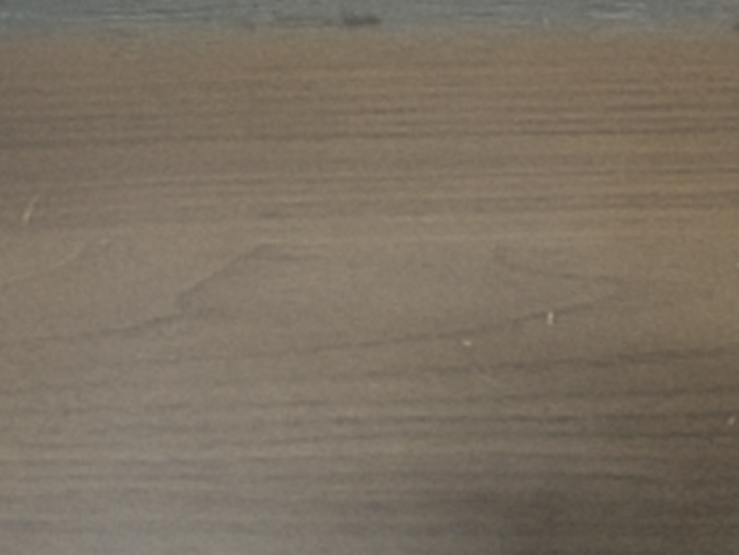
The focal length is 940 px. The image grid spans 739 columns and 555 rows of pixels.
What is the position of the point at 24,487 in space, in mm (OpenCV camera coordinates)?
(-82, 52, 248)

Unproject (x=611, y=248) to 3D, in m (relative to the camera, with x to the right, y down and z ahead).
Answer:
(0.064, -0.008, 0.245)

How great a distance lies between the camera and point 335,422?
24.1 centimetres

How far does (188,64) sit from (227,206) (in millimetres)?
47

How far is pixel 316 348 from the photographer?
9.77 inches

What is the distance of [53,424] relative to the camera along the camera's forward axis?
0.827 feet

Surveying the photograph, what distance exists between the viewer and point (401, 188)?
0.260 metres

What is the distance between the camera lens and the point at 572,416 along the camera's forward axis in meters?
0.231

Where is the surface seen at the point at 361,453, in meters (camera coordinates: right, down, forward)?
(-0.001, 0.044, 0.237)

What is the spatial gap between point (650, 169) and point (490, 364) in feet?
0.231

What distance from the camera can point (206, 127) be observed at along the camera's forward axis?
0.904 ft

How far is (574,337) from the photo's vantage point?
23.8cm

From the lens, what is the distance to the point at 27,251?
270 millimetres

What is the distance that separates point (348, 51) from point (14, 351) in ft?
0.392

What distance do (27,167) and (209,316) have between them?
2.71 inches

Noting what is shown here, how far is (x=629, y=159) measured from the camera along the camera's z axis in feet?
0.829
